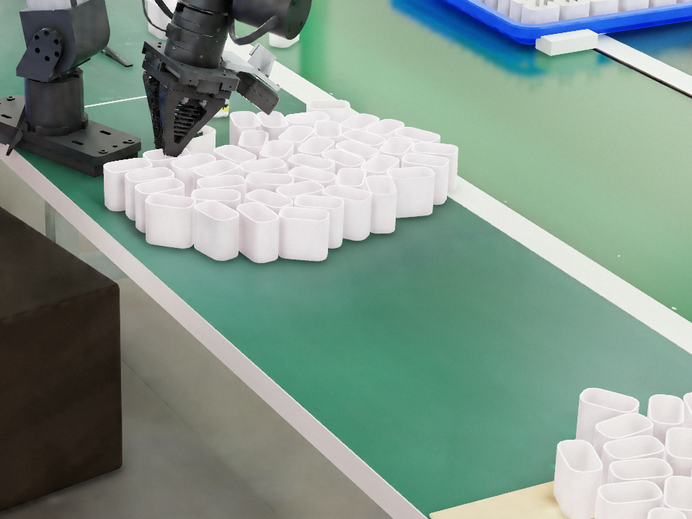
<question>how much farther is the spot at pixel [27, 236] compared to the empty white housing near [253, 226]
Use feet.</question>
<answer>3.6</answer>
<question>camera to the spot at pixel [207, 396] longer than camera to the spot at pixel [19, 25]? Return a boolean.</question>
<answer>True</answer>
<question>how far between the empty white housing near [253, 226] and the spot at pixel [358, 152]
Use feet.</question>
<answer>0.7</answer>
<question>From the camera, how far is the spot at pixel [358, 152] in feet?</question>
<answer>6.6</answer>
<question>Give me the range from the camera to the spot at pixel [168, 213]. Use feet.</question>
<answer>6.1</answer>
